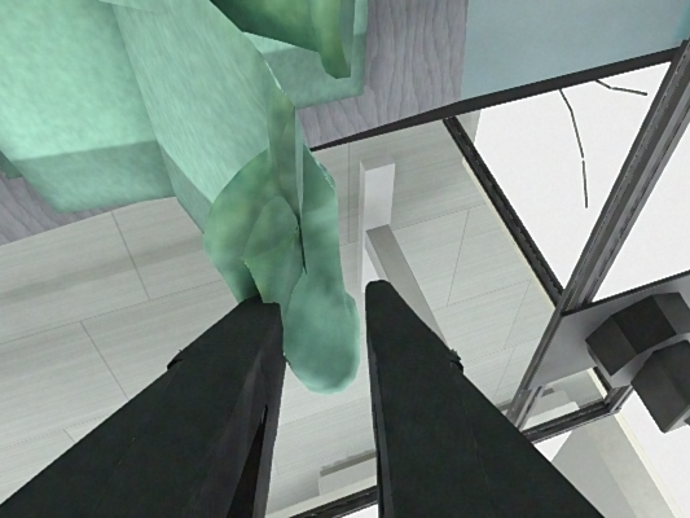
- Estimate depth: the surface at column 363, row 62.
A: 21 centimeters B: 11 centimeters C: 6 centimeters
- A
- I want the one farther from the camera, the surface at column 403, row 324 or the surface at column 176, row 227.
A: the surface at column 403, row 324 B: the surface at column 176, row 227
- B
- Camera distance of the surface at column 412, row 420?
A: 11 centimeters B: 8 centimeters C: 16 centimeters D: 22 centimeters
- B
